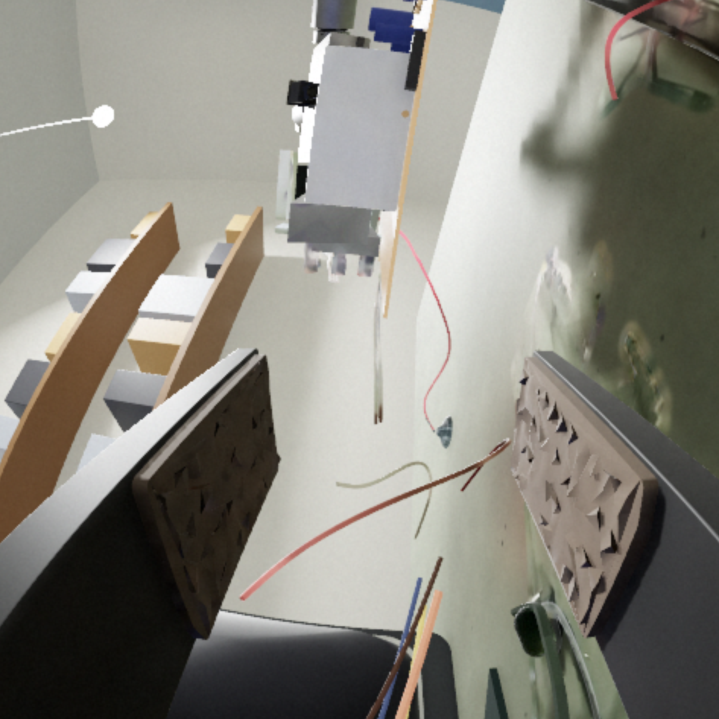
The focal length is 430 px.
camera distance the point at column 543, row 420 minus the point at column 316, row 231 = -14.2 centimetres
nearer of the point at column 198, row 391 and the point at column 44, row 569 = the point at column 44, row 569
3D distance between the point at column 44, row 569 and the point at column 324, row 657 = 41.2 centimetres
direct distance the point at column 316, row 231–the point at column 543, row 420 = 16.7 centimetres
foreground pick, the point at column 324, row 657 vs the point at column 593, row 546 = the point at column 593, row 546
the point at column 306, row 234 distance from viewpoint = 20.6 centimetres
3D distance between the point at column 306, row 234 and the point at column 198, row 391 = 16.1 centimetres
